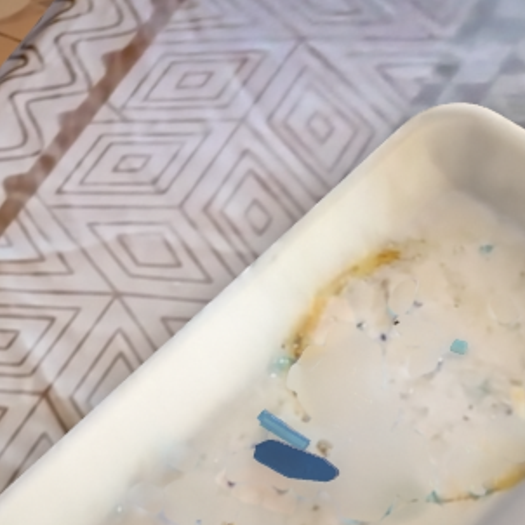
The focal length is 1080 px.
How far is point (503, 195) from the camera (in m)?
0.424
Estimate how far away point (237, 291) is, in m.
0.412
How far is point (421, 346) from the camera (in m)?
0.405
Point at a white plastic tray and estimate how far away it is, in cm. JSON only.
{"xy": [444, 355], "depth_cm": 40.1}
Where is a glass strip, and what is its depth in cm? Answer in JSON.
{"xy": [273, 449], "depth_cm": 39.1}
